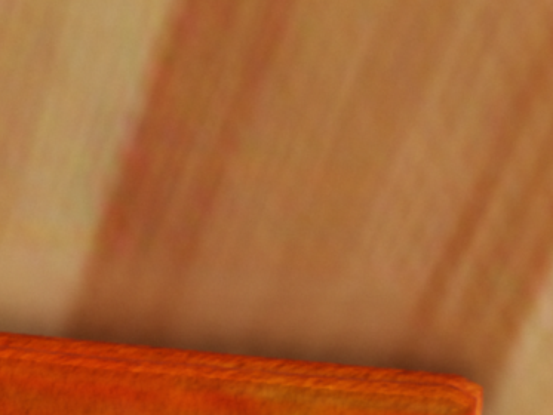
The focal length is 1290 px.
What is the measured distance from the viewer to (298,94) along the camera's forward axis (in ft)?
0.593

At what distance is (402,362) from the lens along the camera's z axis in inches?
7.24

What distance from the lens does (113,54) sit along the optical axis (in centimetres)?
18.9

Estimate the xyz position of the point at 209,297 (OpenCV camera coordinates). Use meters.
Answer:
(-0.010, 0.013, 0.192)

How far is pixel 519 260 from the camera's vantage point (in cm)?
17.5

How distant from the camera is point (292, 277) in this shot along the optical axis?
0.613 ft

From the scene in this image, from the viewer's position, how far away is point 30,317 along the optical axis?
0.203 meters

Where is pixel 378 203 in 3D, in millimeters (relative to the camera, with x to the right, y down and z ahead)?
(14, 0, 180)

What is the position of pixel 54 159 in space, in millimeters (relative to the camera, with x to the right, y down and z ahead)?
(-33, -7, 196)

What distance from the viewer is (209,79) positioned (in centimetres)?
18.5

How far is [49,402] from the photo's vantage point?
0.187 metres

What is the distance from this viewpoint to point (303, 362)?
18.5 cm
